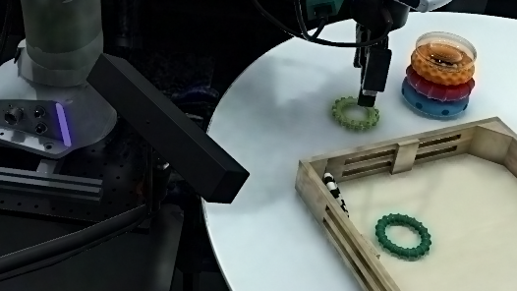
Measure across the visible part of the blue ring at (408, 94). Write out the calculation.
Actual span ≈ 9.1 cm
Opposite edges: (401, 89), (463, 110)
Span in pixels = √((463 − 401)² + (110 − 89)²) = 65 px
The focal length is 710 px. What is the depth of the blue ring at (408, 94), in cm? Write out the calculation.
Distance = focal length × actual span ÷ span in pixels = 710 × 9.1 ÷ 65 = 99.4 cm
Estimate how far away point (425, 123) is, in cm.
103.5
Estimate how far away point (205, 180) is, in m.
0.540
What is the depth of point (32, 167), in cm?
108.1
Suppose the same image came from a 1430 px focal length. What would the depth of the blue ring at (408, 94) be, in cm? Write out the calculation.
Distance = focal length × actual span ÷ span in pixels = 1430 × 9.1 ÷ 65 = 200.2 cm
